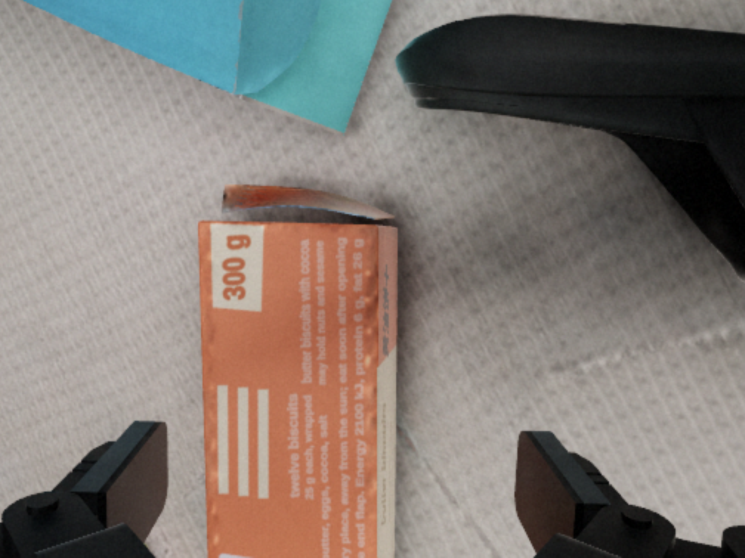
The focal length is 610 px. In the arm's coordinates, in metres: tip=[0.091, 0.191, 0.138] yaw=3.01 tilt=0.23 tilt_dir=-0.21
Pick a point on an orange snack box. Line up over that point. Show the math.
Orange snack box: at (280, 298)
Where the gripper would land: (416, 328)
Offset right in the image ≈ -0.056 m
Offset up in the image ≈ 0.019 m
Image right, in the arm's axes = (cos(yaw), sin(yaw)) = (cos(3.01), sin(3.01)) = (-0.991, 0.131)
Image up, in the arm's axes = (-sin(yaw), cos(yaw)) = (-0.131, -0.991)
Move = offset right × image right + offset up × image up = -0.056 × (-0.991, 0.131) + 0.019 × (-0.131, -0.991) = (0.053, -0.026) m
New position = tip + move = (0.091, 0.191) + (0.053, -0.026) = (0.144, 0.165) m
Distance to move = √(0.053² + (-0.026)²) = 0.059 m
Lined up to begin with (within 0.02 m)? 0.059 ≥ 0.02, so no
